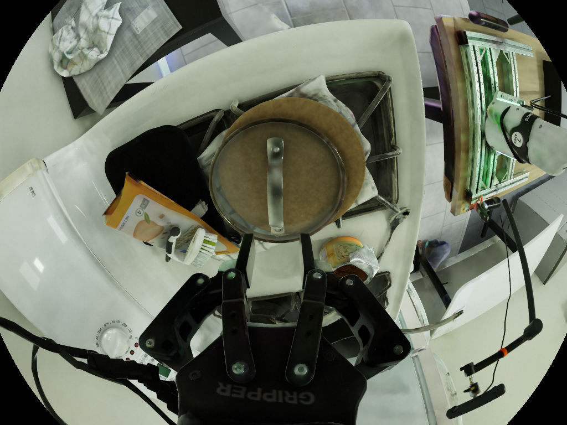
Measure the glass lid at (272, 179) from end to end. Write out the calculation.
Physical size ≈ 16.3 cm
Edge pixels: (210, 167), (344, 194)
Apparent size = √((344 − 210)² + (194 − 167)²) = 137 px
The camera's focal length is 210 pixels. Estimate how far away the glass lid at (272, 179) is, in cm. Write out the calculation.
Depth = focal length × physical size ÷ apparent size = 210 × 16.3 ÷ 137 = 25.0 cm
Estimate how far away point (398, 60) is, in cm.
20.5
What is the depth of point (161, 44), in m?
0.297
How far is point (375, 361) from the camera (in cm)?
7.2
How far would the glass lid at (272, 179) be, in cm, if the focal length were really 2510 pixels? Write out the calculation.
Depth = focal length × physical size ÷ apparent size = 2510 × 16.3 ÷ 137 = 298.6 cm
